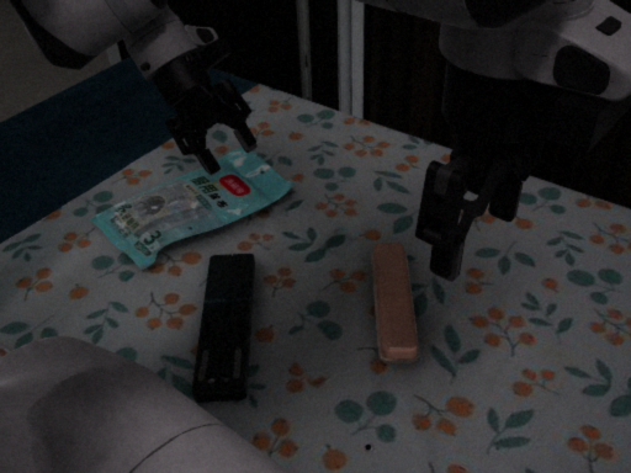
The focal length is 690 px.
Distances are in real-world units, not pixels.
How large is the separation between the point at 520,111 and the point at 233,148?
0.813 metres

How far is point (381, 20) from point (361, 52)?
0.252ft

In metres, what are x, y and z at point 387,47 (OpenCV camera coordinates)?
(0.147, -0.385, 1.399)

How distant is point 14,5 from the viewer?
31.48 inches

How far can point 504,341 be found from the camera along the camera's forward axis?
2.753 feet

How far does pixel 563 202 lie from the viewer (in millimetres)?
1040

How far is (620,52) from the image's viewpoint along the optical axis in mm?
378

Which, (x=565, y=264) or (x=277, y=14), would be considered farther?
(x=277, y=14)

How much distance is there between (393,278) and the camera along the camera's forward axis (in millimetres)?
894

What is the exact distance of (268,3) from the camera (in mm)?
1844

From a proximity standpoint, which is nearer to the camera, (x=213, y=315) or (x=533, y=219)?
(x=213, y=315)

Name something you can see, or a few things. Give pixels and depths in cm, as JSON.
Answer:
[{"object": "flat black bar", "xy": [236, 304], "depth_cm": 88.4}, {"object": "pink bar", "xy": [393, 276], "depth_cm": 89.7}]

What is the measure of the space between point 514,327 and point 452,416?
161mm

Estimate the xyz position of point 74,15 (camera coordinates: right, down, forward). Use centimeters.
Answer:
(-29.7, -27.3, 84.8)

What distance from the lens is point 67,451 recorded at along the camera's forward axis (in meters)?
0.263

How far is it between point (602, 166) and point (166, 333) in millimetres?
1049

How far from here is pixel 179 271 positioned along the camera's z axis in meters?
0.959

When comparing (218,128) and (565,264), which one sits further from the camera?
(218,128)
